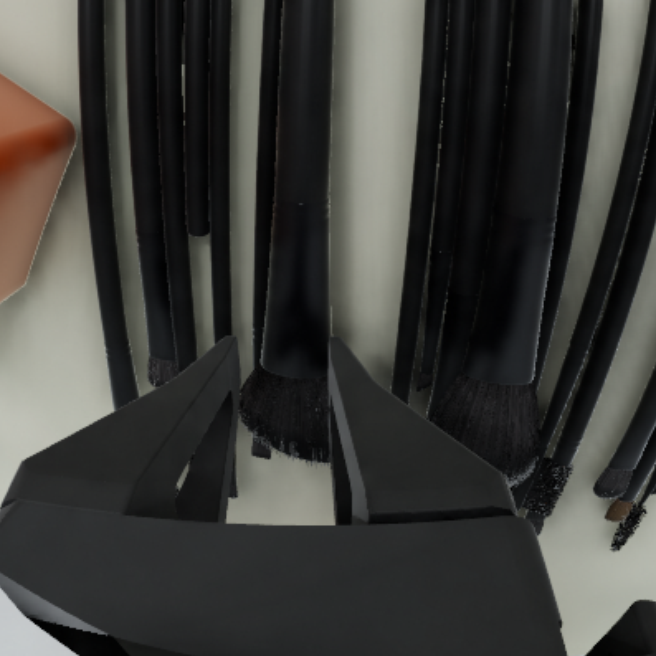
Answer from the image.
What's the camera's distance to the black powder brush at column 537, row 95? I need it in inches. 4.2
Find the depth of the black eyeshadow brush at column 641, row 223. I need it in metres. 0.122
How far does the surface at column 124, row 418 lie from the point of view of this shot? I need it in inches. 3.4
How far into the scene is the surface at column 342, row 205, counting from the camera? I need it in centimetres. 13.9
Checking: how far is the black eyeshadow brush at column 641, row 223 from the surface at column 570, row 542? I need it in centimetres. 12.5
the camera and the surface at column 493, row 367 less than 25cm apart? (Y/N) Y.
